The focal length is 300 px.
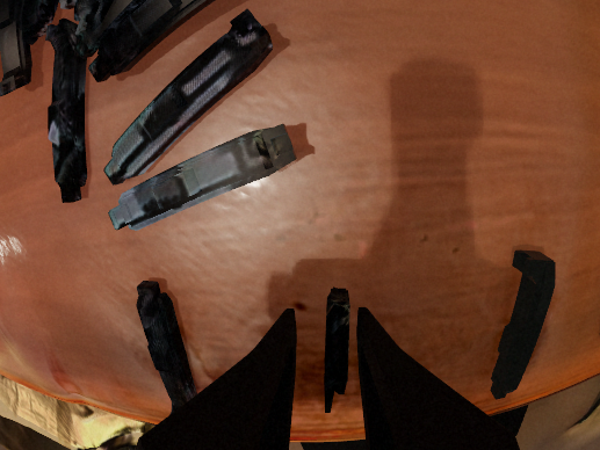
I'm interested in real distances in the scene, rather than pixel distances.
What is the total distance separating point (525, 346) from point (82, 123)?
207 mm

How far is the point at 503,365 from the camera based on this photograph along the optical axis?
0.107 meters

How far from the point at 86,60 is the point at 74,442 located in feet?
0.980

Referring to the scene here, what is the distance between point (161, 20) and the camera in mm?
76

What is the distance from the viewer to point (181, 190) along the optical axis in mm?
93

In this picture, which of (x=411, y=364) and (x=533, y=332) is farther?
(x=533, y=332)

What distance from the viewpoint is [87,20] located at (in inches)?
2.68

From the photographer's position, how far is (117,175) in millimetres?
99

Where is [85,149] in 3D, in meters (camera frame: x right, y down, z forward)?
(-0.091, -0.032, 0.104)

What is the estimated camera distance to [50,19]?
8.6 centimetres

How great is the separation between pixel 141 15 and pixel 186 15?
0.015 metres

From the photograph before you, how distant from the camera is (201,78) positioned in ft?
0.283

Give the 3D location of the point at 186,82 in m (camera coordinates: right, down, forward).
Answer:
(-0.037, -0.046, 0.087)

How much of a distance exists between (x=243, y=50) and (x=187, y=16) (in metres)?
0.026

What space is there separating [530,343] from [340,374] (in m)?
0.083

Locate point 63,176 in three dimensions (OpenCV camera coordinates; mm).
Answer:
(-97, -20, 98)

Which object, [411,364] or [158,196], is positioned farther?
[158,196]

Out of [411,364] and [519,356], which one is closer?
[411,364]

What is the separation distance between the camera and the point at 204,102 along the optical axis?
3.56 inches

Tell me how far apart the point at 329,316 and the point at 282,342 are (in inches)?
0.93

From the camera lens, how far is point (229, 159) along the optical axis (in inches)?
3.65
